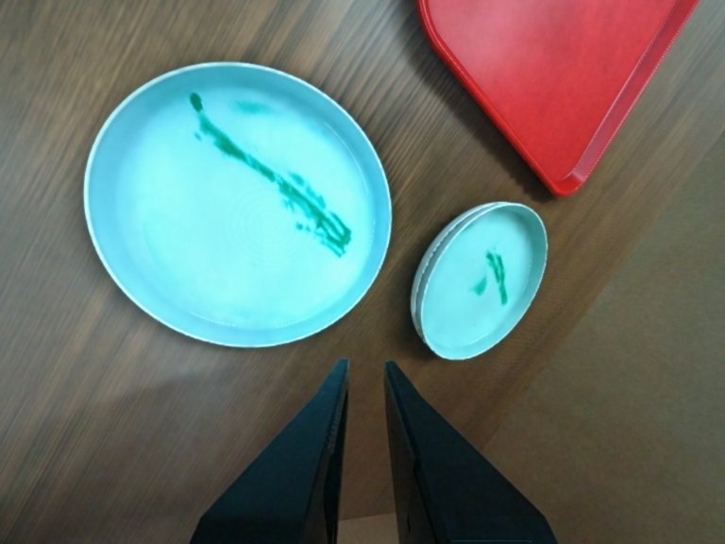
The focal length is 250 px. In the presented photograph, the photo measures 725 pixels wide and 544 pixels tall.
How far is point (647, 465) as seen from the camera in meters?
0.352

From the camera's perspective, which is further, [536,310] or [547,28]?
[536,310]

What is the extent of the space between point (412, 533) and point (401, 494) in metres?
0.012

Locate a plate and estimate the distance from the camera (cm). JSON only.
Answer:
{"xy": [465, 299], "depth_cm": 28.9}

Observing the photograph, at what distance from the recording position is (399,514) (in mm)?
85

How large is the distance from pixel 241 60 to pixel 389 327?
0.251 m

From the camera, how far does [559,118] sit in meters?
0.264

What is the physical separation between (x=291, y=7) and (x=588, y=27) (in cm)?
28.8

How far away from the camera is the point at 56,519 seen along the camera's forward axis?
200 mm

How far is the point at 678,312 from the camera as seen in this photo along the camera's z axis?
391mm

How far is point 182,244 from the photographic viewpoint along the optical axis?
16.4cm

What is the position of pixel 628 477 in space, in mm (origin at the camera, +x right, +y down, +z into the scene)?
(390, 301, 360)

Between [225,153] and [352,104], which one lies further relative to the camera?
[352,104]

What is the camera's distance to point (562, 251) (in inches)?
14.41

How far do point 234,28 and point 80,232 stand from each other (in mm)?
150

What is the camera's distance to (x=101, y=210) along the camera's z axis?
133 millimetres

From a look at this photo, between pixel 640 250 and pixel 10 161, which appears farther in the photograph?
pixel 640 250

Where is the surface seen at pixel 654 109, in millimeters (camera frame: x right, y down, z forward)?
(398, -222, 334)
